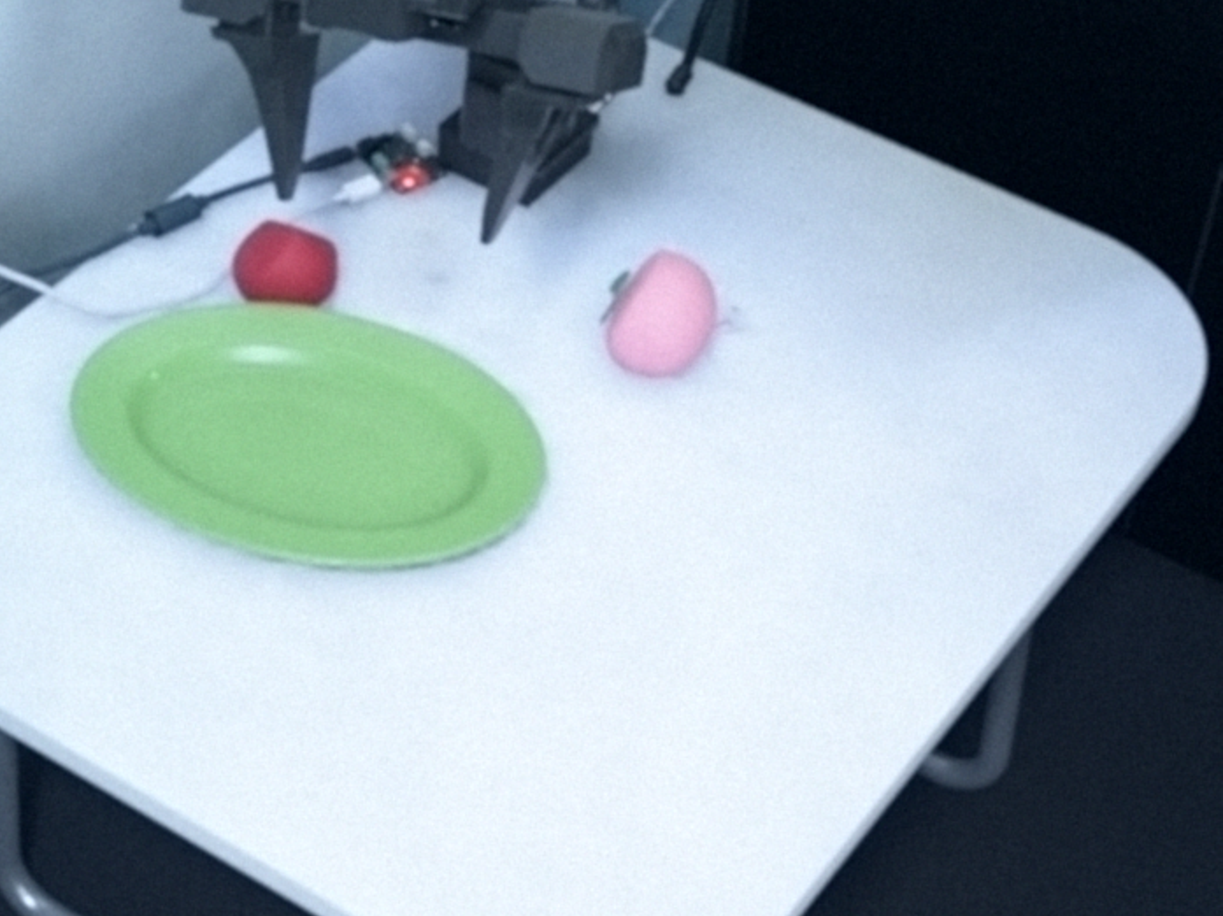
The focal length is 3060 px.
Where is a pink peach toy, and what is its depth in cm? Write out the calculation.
Position in the image: (650, 307)
Edges: (614, 361), (705, 270)
Size in pixels = √((705 - 614)² + (361 - 270)²) = 129 px
Physical size ≈ 6.3 cm
Distance = focal length · physical size / size in pixels = 3060 · 6.3 / 129 = 149.4 cm
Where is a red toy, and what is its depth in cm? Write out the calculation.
Position in the image: (265, 269)
Edges: (231, 259), (338, 267)
Size in pixels = √((338 - 231)² + (267 - 259)²) = 107 px
Physical size ≈ 5.4 cm
Distance = focal length · physical size / size in pixels = 3060 · 5.4 / 107 = 154.4 cm
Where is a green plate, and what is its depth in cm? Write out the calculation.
Position in the image: (283, 481)
Edges: (72, 387), (543, 481)
Size in pixels = √((543 - 72)² + (481 - 387)²) = 480 px
Physical size ≈ 22.9 cm
Distance = focal length · physical size / size in pixels = 3060 · 22.9 / 480 = 146.0 cm
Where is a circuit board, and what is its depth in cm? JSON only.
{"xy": [414, 169], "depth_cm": 160.5}
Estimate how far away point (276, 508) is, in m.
1.414
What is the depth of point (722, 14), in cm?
183.3
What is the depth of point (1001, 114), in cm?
176.0
